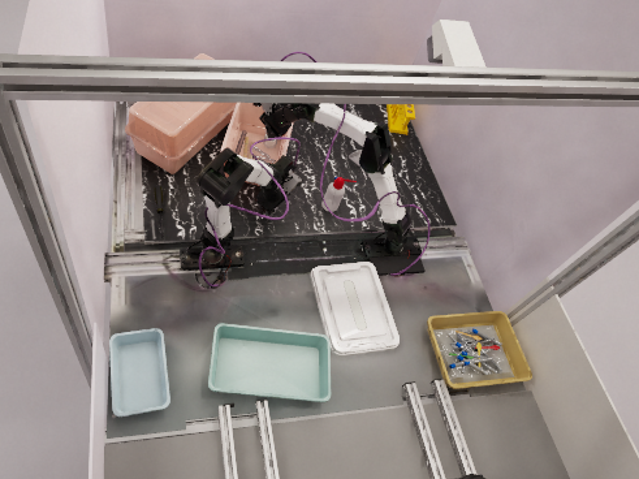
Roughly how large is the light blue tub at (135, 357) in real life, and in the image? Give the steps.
Actual span ≈ 21.7 cm
Opposite edges: (134, 331), (142, 412)
Span in pixels = √((142 - 134)² + (412 - 331)²) = 81 px
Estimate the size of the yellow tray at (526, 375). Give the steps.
Actual span ≈ 22.9 cm
Opposite edges: (475, 312), (483, 386)
Span in pixels = √((483 - 475)² + (386 - 312)²) = 74 px
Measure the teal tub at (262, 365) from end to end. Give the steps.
Actual span ≈ 33.1 cm
Opposite edges: (211, 356), (330, 369)
Span in pixels = √((330 - 211)² + (369 - 356)²) = 120 px
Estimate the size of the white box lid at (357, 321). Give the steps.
Actual span ≈ 29.3 cm
Opposite edges: (342, 264), (366, 352)
Span in pixels = √((366 - 342)² + (352 - 264)²) = 91 px
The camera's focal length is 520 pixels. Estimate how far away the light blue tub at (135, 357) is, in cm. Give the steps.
Distance = focal length · actual span / span in pixels = 520 · 21.7 / 81 = 139.3 cm
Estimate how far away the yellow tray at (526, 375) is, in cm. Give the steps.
Distance = focal length · actual span / span in pixels = 520 · 22.9 / 74 = 160.9 cm
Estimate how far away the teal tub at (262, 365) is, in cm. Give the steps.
Distance = focal length · actual span / span in pixels = 520 · 33.1 / 120 = 143.4 cm
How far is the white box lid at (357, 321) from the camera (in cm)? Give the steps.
Distance = focal length · actual span / span in pixels = 520 · 29.3 / 91 = 167.4 cm
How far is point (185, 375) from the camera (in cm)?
142.2
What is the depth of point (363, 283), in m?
1.653
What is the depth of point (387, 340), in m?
1.559
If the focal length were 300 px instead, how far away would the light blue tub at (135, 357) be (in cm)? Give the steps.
Distance = focal length · actual span / span in pixels = 300 · 21.7 / 81 = 80.4 cm
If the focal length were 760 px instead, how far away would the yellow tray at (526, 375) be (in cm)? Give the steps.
Distance = focal length · actual span / span in pixels = 760 · 22.9 / 74 = 235.2 cm
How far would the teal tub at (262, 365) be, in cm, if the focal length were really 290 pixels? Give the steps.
Distance = focal length · actual span / span in pixels = 290 · 33.1 / 120 = 80.0 cm
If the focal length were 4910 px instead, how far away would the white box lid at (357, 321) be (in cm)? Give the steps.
Distance = focal length · actual span / span in pixels = 4910 · 29.3 / 91 = 1580.9 cm
